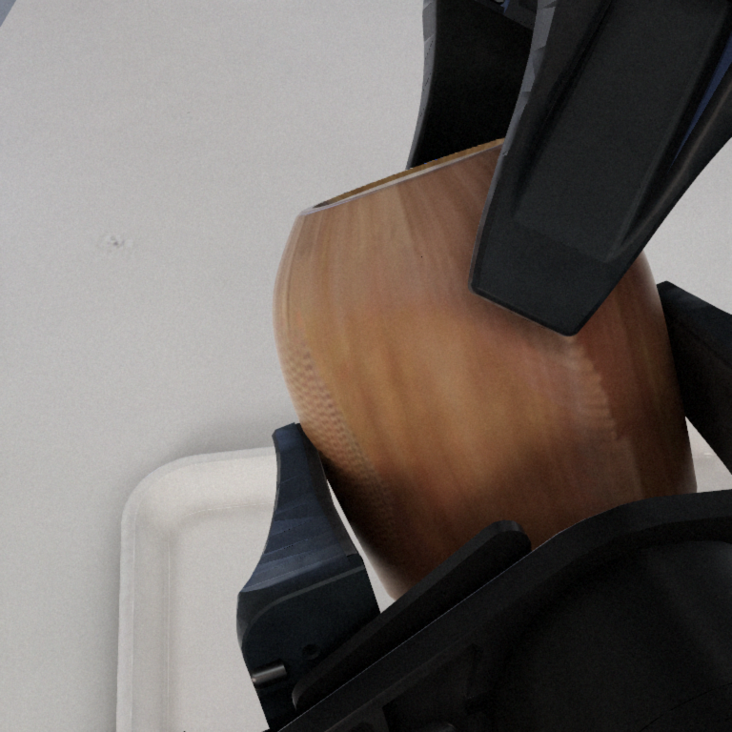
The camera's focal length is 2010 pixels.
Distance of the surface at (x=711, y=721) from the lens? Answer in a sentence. From the viewpoint of this photo, the surface at (x=711, y=721) is 29.3 cm away.
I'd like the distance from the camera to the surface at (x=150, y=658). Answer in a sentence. Along the camera's viewing axis, the surface at (x=150, y=658) is 68.3 cm out.
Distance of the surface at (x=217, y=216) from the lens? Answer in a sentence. The surface at (x=217, y=216) has a depth from the camera of 85.5 cm.
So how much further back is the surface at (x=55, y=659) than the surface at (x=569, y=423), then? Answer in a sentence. The extra depth of the surface at (x=55, y=659) over the surface at (x=569, y=423) is 33.0 cm.
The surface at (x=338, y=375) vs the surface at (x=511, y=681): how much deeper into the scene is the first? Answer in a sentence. Behind the surface at (x=511, y=681), at a greater camera distance, sits the surface at (x=338, y=375), by 5.0 cm.
